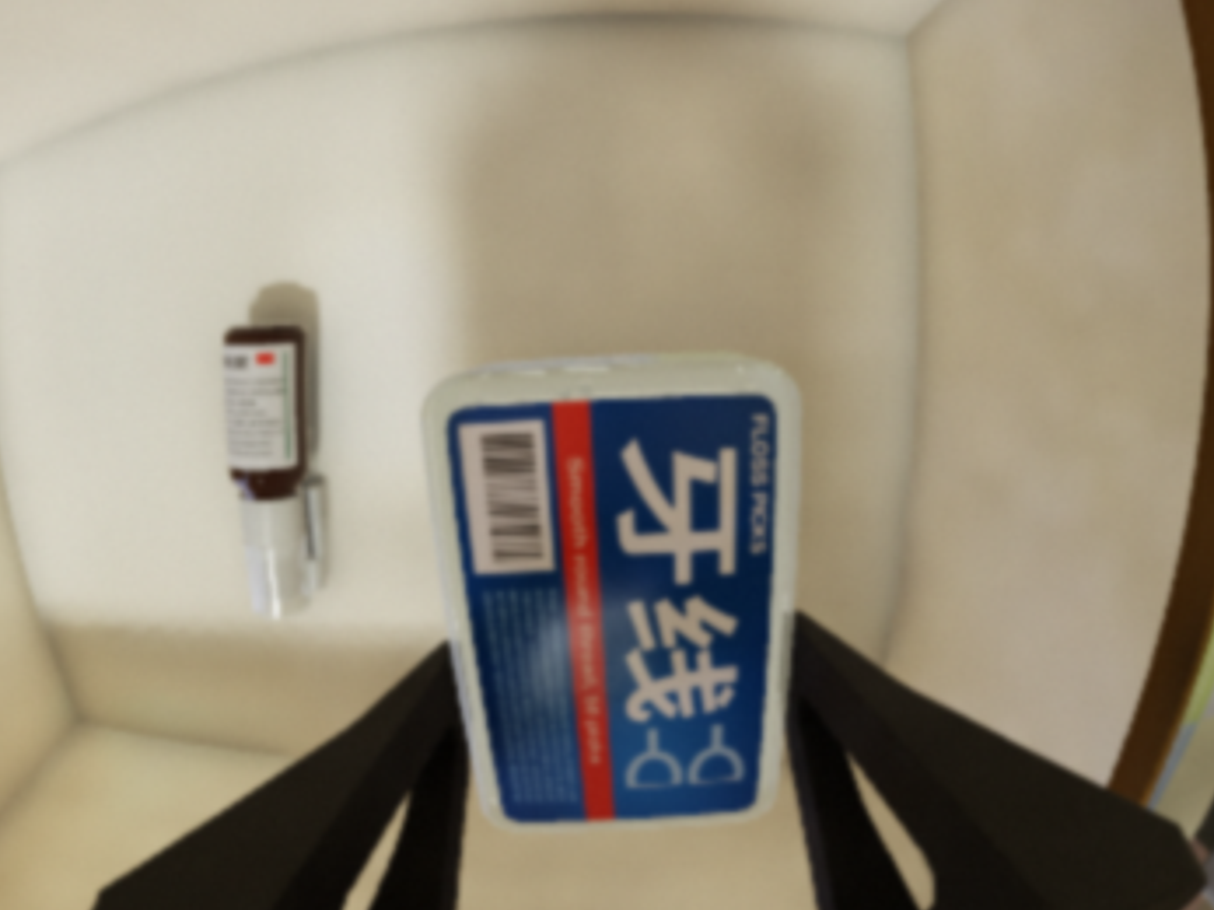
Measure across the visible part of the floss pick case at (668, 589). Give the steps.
Real span ≈ 5.4 cm
Edge pixels: (444, 600), (793, 584)
Span in pixels = √((793 - 444)² + (600 - 584)²) = 349 px
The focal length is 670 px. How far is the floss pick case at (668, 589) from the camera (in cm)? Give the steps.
Distance from the camera = focal length × real span / span in pixels = 670 × 5.4 / 349 = 10.4 cm
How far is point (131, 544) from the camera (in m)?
0.195
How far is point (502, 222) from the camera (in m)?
0.170
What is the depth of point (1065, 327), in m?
0.110
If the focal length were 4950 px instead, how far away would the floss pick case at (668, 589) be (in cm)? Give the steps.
Distance from the camera = focal length × real span / span in pixels = 4950 × 5.4 / 349 = 76.6 cm
